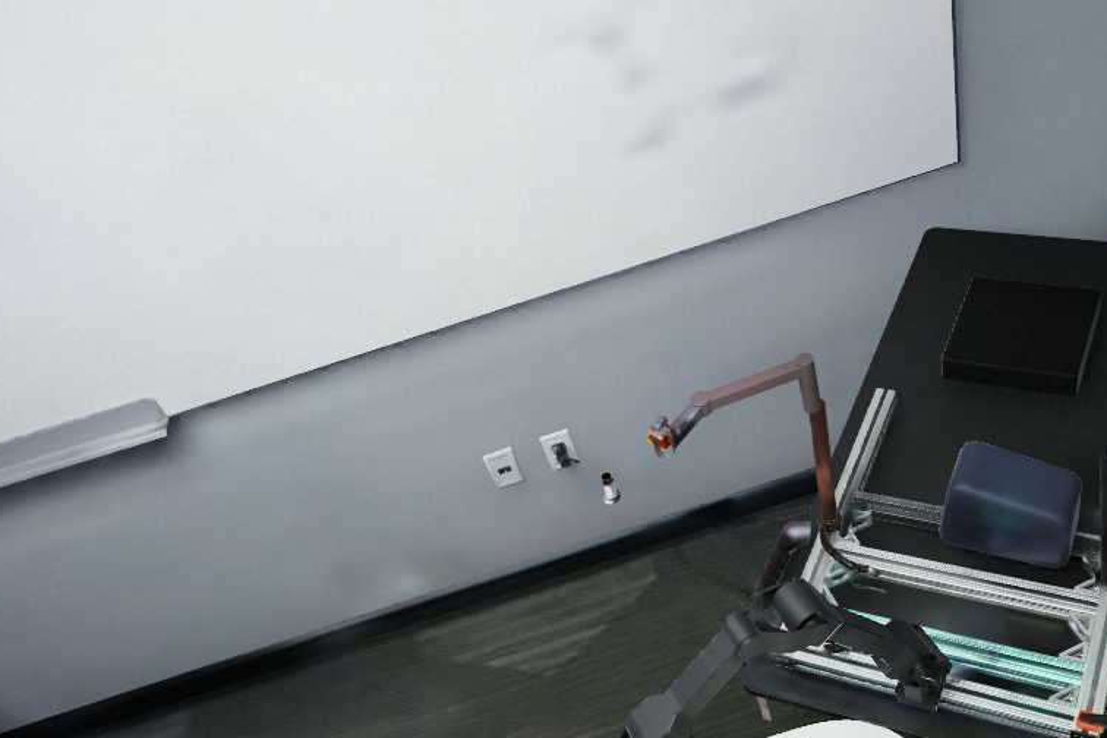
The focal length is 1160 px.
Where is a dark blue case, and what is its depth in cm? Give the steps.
Location: (1002, 516)
Endpoints: (947, 489), (1078, 519)
Size in pixels = √((1078 - 947)² + (519 - 489)²) = 134 px
Actual size ≈ 20.4 cm
Depth = focal length · actual size / size in pixels = 1160 · 20.4 / 134 = 176.6 cm
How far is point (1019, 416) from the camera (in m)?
2.127
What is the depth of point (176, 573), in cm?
277.7
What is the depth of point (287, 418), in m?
2.542
